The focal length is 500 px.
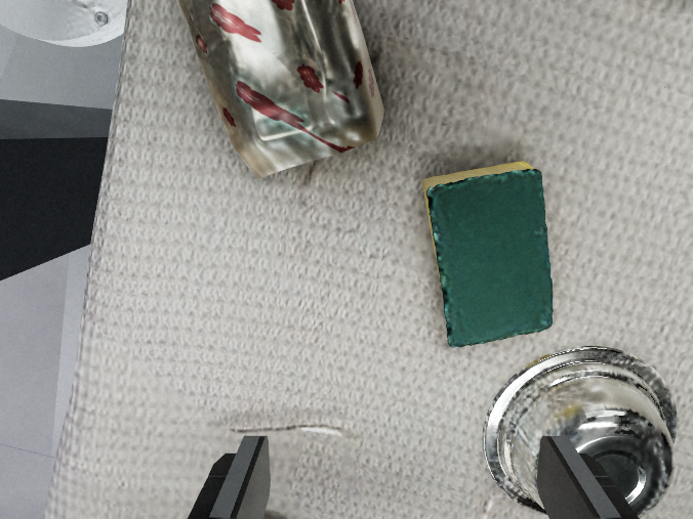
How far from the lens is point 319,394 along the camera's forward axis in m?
0.332

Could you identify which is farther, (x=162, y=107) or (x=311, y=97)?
(x=162, y=107)

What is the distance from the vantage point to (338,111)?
0.252 meters

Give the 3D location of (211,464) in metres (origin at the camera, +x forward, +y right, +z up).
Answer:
(0.347, -0.092, -0.141)

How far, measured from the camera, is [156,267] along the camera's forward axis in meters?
0.309

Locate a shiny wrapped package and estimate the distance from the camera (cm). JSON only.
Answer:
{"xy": [318, 96], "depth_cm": 24.9}

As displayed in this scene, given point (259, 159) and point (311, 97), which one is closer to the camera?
point (311, 97)

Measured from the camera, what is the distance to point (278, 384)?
330mm

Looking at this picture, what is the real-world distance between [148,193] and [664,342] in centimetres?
33.6

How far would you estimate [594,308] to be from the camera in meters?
0.310

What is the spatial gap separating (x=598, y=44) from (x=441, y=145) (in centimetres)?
10.2

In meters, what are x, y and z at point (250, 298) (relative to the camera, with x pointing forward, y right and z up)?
(0.315, -0.060, -0.024)

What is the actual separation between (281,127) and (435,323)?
0.504ft

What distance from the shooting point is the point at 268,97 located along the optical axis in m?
0.247

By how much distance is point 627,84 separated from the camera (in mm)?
277

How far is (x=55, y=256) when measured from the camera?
1.905 ft

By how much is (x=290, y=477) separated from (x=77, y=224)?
1.397 feet
